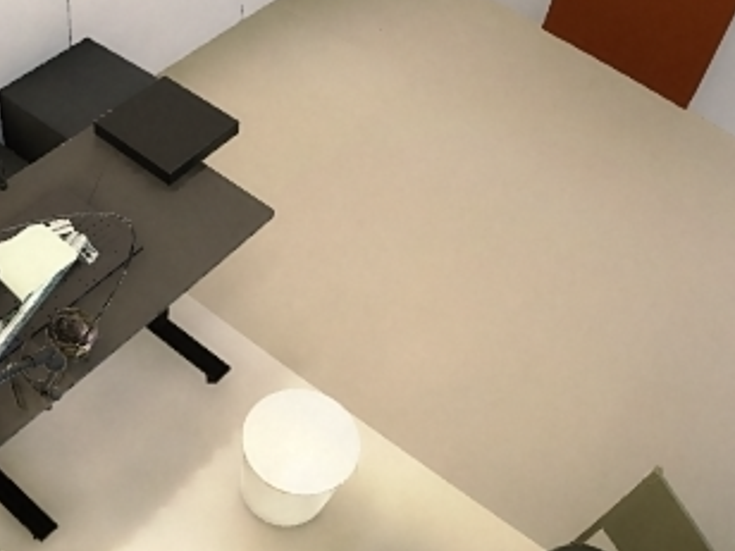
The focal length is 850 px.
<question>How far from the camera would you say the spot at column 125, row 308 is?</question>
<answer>Roughly 1.98 metres from the viewpoint.</answer>
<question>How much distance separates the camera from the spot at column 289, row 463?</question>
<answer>It's roughly 2.28 metres from the lens.</answer>
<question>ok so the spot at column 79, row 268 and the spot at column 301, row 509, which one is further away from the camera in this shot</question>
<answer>The spot at column 301, row 509.</answer>
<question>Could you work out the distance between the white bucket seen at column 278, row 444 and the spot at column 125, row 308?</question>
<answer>0.61 metres or so.</answer>
